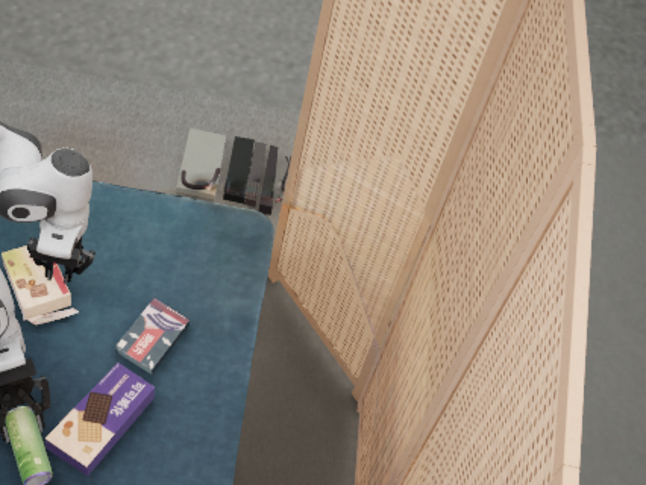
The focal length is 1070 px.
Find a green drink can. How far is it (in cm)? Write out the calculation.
Position in the image: (20, 419)
Endpoints: (13, 450), (42, 442)
Size in the image = √((42 - 13)² + (450 - 442)²) = 30 px
True size ≈ 5.4 cm
Distance from the camera = focal length × true size / size in the image = 1070 × 5.4 / 30 = 192.6 cm
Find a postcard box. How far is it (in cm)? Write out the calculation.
Position in the image: (149, 325)
Endpoints: (135, 322), (171, 350)
Size in the image = √((171 - 135)² + (350 - 322)²) = 46 px
True size ≈ 9.7 cm
Distance from the camera = focal length × true size / size in the image = 1070 × 9.7 / 46 = 225.6 cm
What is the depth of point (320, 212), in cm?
278.0
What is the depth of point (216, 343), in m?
2.258
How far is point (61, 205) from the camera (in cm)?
192.7
